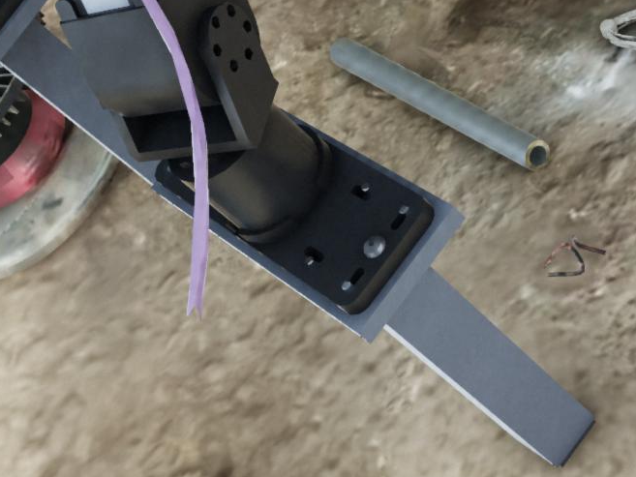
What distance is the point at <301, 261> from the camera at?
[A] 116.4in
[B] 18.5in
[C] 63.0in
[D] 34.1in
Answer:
D
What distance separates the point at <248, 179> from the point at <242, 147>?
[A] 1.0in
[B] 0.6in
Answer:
A
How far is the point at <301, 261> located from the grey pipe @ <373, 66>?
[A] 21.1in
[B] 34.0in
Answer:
A
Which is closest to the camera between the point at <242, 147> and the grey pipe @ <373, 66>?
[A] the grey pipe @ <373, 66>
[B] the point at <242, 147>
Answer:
B
